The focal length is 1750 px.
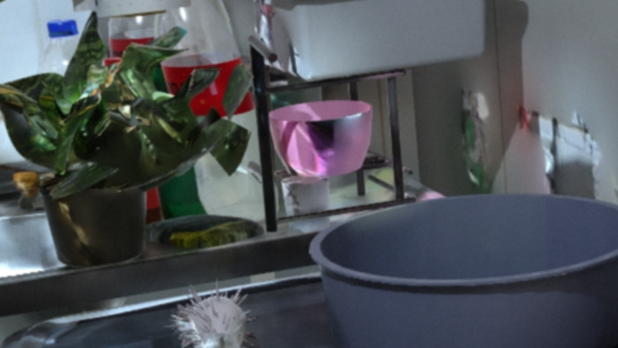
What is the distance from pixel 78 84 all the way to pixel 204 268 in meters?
0.27

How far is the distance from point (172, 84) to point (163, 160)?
0.15 metres

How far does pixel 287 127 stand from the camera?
7.173ft

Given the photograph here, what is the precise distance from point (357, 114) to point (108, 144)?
37.8cm

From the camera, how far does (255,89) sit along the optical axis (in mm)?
2122

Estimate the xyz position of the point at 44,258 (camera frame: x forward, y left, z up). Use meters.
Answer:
(2.453, 0.372, -0.119)

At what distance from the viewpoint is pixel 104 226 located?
82.26 inches

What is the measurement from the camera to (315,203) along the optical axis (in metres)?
2.18

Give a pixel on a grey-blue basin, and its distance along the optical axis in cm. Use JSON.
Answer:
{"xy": [538, 311], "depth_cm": 166.8}

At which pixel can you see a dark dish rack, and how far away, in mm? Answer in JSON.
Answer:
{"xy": [257, 64], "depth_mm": 2114}

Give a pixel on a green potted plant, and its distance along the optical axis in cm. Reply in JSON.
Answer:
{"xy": [54, 115], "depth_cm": 203.5}

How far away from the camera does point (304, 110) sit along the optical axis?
229.6cm

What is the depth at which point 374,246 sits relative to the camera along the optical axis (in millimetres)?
1940

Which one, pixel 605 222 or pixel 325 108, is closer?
pixel 605 222

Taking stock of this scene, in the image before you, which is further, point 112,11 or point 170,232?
point 170,232

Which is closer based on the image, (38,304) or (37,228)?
(38,304)

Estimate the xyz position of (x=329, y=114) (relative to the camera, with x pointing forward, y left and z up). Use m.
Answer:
(2.298, -0.027, 0.079)

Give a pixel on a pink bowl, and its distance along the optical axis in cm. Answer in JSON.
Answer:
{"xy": [324, 132], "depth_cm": 217.4}

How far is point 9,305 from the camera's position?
2.01 metres

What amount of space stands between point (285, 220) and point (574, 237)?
39.8 centimetres

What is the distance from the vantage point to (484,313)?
1.66 metres
